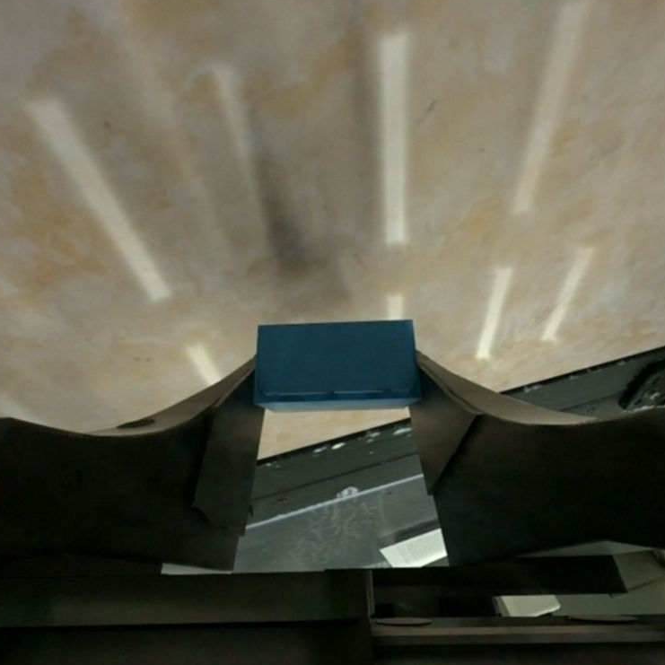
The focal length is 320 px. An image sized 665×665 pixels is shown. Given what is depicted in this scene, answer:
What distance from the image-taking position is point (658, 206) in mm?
189

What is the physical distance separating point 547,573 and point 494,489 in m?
0.017

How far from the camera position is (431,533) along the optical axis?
493mm

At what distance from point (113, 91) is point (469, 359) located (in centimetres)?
25.1

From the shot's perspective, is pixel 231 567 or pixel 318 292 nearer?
pixel 231 567

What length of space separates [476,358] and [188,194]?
8.79 inches

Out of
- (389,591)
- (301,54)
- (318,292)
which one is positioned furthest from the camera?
(318,292)

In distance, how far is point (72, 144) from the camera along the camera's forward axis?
11.2 cm

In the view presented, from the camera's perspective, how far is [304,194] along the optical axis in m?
0.140

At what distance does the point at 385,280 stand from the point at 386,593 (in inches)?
5.69

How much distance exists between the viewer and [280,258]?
6.20 inches

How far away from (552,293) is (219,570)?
0.245 meters

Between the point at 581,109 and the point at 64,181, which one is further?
the point at 581,109

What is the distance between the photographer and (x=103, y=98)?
0.107 m

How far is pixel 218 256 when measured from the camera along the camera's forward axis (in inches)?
5.90

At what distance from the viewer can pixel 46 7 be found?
0.092 meters

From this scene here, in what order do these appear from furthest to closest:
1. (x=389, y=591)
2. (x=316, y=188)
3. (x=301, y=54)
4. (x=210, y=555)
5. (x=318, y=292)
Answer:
1. (x=318, y=292)
2. (x=316, y=188)
3. (x=301, y=54)
4. (x=210, y=555)
5. (x=389, y=591)

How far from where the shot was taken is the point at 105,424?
205 millimetres

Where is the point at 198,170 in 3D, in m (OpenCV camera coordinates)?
(-0.053, -0.065, 0.126)

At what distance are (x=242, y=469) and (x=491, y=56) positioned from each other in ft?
0.597

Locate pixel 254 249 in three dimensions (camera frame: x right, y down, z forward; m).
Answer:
(-0.037, -0.040, 0.152)

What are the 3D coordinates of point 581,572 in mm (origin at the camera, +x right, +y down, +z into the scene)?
(50, 48, 63)

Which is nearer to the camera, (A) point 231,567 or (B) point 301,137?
(A) point 231,567
